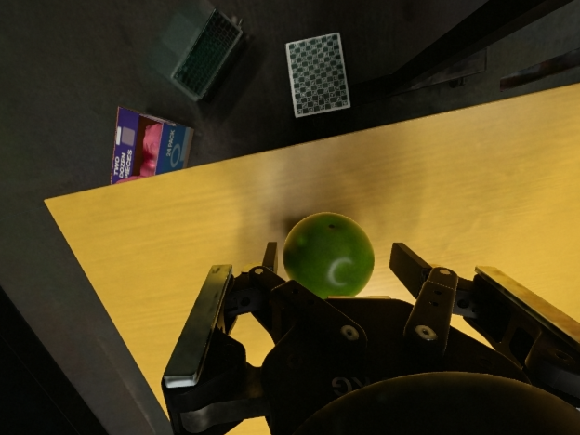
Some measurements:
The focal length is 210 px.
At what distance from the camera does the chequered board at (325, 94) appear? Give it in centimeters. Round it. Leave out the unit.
72
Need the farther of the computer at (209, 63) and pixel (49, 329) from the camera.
pixel (49, 329)
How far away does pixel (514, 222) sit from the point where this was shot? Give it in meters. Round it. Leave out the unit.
0.19
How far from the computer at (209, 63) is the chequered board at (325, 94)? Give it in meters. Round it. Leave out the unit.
0.41
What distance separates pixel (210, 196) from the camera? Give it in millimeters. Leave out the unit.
181
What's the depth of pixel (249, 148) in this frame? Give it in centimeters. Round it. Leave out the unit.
88
